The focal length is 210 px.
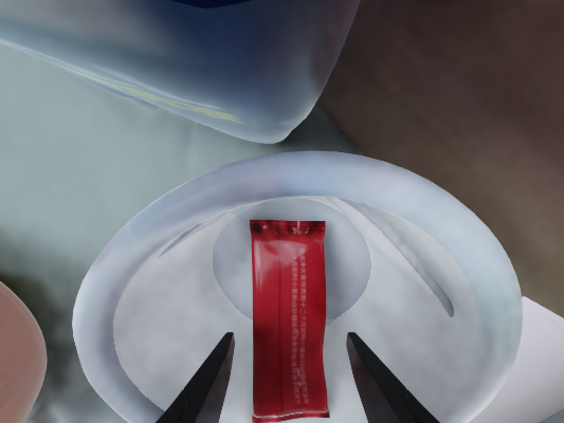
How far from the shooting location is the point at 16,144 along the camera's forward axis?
0.137 meters

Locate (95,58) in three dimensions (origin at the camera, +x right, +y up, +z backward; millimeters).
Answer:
(-20, 16, -22)

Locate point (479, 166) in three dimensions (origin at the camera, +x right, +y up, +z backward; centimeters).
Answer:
(6.2, 1.4, -6.5)

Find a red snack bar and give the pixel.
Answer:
(293,313)

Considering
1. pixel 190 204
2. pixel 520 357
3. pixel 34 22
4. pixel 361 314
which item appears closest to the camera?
pixel 34 22

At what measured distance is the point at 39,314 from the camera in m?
0.171

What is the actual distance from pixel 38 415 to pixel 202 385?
0.264 meters

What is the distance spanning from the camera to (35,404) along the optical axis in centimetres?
19.5

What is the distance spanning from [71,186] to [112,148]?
4.3 centimetres

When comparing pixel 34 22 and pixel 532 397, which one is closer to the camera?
pixel 34 22

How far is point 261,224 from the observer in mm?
135

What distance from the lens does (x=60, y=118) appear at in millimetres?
134

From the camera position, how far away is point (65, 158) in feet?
0.459

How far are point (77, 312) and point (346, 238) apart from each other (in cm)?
14.1

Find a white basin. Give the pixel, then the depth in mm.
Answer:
(369,215), 88 mm

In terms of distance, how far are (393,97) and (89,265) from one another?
0.225 meters

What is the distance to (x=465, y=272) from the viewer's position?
0.256ft

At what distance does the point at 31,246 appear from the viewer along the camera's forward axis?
6.14 inches

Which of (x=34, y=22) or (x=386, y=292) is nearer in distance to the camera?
(x=34, y=22)
